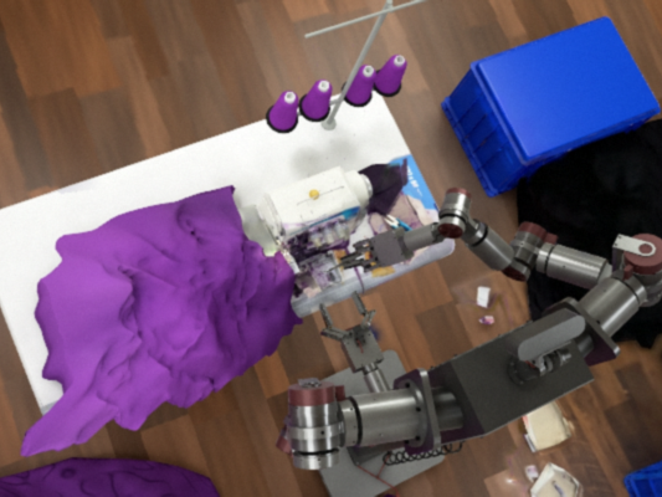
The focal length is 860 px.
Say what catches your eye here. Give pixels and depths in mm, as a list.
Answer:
- purple fabric garment (134,337): 2017 mm
- white overlock sewing machine (276,209): 2083 mm
- blue crate (504,145): 3115 mm
- purple thread cone (395,75): 2241 mm

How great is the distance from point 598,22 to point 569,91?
334 millimetres

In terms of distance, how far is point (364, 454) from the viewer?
109.38 inches

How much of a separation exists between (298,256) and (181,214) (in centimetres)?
32.7

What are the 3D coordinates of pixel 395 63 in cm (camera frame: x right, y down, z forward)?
(16.6, -47.6, 222.1)

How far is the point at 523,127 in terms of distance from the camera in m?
3.05

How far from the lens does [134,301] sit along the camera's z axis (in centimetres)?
206.0

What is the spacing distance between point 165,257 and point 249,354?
13.00 inches

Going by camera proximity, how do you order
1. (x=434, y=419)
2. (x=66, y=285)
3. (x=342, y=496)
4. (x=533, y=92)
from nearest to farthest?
(x=434, y=419), (x=66, y=285), (x=342, y=496), (x=533, y=92)

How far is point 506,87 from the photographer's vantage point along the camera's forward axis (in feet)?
10.10

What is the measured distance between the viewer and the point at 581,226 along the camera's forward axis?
10.363ft

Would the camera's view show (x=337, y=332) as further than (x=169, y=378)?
Yes

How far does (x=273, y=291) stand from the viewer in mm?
2160

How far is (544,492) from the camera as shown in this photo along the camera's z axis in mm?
3026

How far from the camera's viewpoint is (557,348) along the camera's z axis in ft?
5.31

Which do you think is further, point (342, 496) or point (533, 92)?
point (533, 92)

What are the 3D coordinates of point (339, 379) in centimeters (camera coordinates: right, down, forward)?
(3.0, 44.9, 294.7)

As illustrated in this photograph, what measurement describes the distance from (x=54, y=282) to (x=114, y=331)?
0.620 feet
